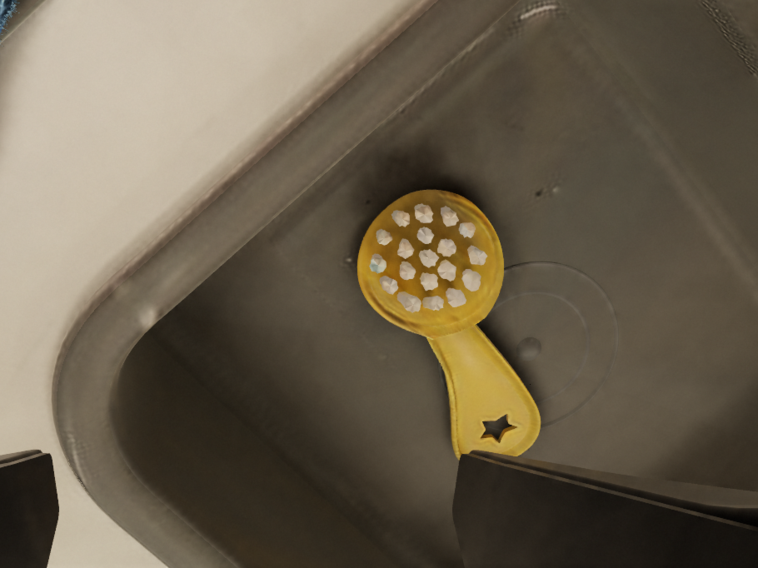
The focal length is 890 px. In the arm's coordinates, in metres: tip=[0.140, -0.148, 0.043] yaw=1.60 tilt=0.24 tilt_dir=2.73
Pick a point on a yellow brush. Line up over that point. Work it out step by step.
Yellow brush: at (426, 288)
Spot straight below the gripper: (203, 191)
Error right in the image ~ 0.059 m
Error up in the image ~ -0.024 m
Image right, in the arm's axes = (cos(yaw), sin(yaw)) = (cos(1.60), sin(1.60)) = (-0.029, 1.000)
Image up, in the arm's axes = (-sin(yaw), cos(yaw)) = (-1.000, -0.029)
Move = error right * image right + error up * image up = 0.059 * (-0.029, 1.000) + (-0.024) * (-1.000, -0.029) = (0.022, 0.060) m
Target = tip + move = (0.140, -0.148) + (0.022, 0.060) = (0.162, -0.088) m
Distance to move = sqrt(0.022**2 + 0.060**2) = 0.064 m
Already lined up (within 0.02 m)? 0.064 >= 0.02, so no
